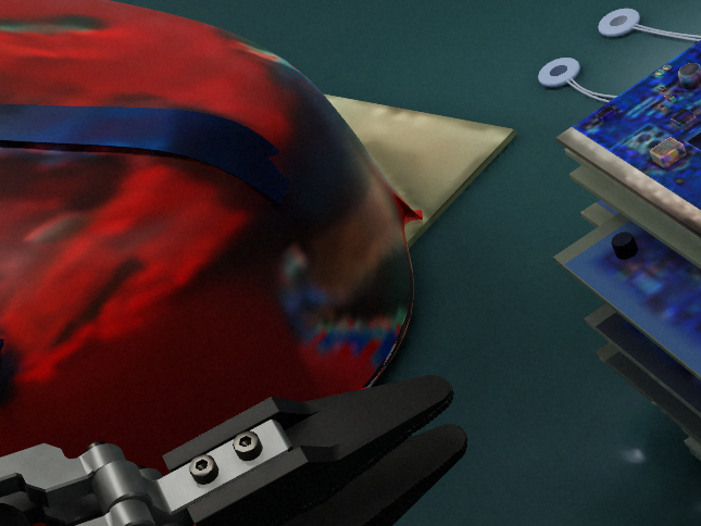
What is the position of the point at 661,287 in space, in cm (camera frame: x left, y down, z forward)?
(-7.5, 0.6, 38.9)

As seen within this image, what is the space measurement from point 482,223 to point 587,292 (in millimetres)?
70

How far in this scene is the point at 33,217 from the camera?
536mm

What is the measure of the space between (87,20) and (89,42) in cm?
4.3

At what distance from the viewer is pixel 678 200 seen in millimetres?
379

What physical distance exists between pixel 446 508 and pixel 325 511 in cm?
18.5

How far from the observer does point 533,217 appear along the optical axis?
2.037ft

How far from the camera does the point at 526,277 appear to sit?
0.59 m

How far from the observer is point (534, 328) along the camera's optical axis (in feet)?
1.88

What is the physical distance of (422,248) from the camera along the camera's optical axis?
24.98 inches

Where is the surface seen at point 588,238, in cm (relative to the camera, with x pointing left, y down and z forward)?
(-6.1, -0.6, 41.4)

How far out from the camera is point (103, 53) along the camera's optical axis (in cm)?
66.6

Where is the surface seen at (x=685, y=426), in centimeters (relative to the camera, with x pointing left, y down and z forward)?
(-8.3, 4.1, 40.1)

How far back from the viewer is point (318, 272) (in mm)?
547

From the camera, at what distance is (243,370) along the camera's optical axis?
53.8cm
